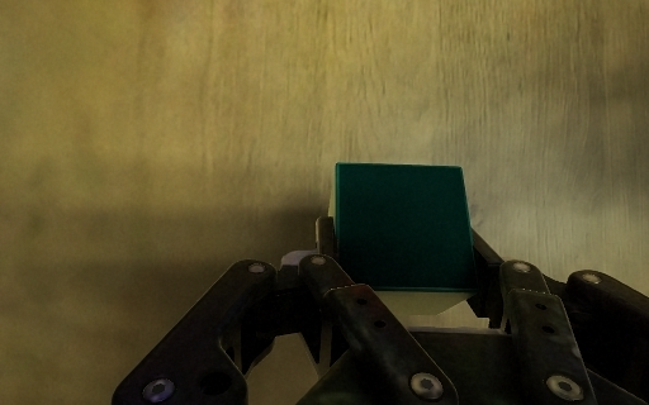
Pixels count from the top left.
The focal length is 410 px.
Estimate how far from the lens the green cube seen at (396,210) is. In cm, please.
15.2 cm
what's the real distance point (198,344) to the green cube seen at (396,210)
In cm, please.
8.9 cm
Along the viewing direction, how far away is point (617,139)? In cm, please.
25.3 cm
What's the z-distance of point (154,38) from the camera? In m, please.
0.250 m
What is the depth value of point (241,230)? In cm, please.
24.5 cm
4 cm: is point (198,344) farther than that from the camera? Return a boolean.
true
